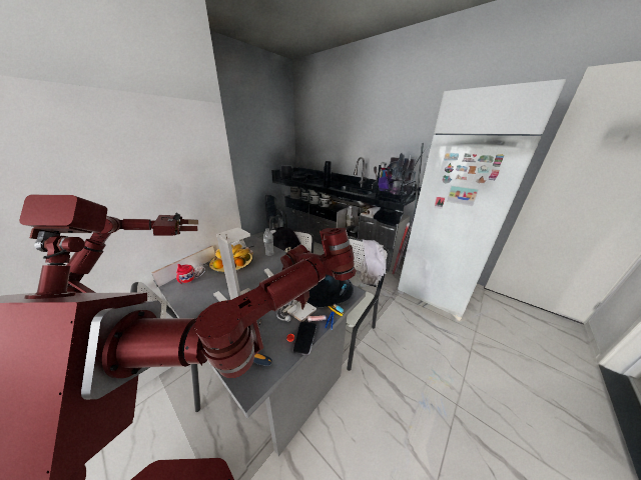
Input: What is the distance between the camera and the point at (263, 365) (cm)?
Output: 83.5 centimeters.
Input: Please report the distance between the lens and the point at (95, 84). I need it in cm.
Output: 90.8 centimeters.
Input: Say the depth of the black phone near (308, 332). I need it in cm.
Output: 96.9 centimeters.
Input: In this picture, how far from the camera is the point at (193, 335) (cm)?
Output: 41.6 centimeters.
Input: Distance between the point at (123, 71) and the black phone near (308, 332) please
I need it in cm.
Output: 147.5 centimeters.
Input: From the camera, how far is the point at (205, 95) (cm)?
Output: 122.0 centimeters.
